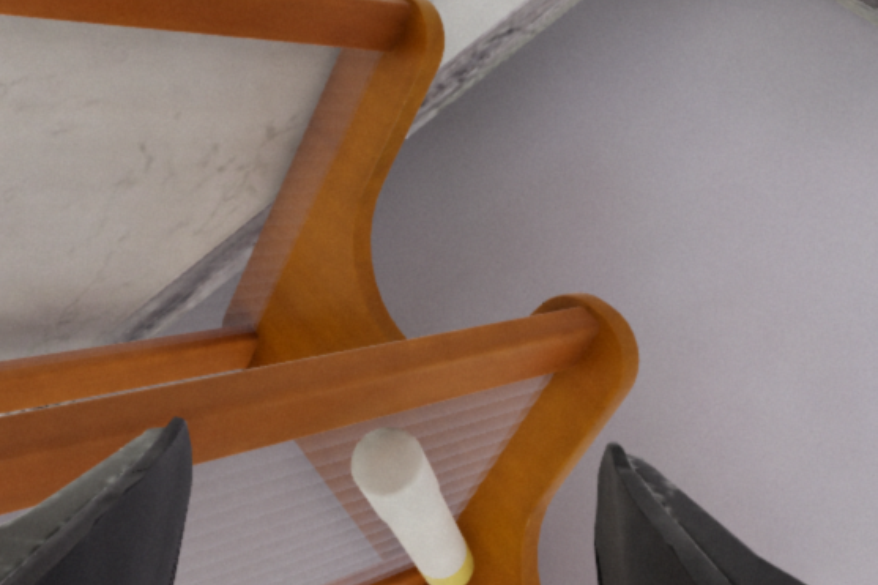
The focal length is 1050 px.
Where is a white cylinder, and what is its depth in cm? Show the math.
Location: (427, 551)
Endpoints: (414, 562), (461, 533)
Apparent size = √((461 − 414)² + (562 − 533)²) = 55 px
Actual size ≈ 1.9 cm
Distance = focal length × actual size ÷ apparent size = 1050 × 1.9 ÷ 55 = 36.3 cm
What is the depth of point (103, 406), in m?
0.221
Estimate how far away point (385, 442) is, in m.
0.296
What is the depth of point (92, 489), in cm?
11.8
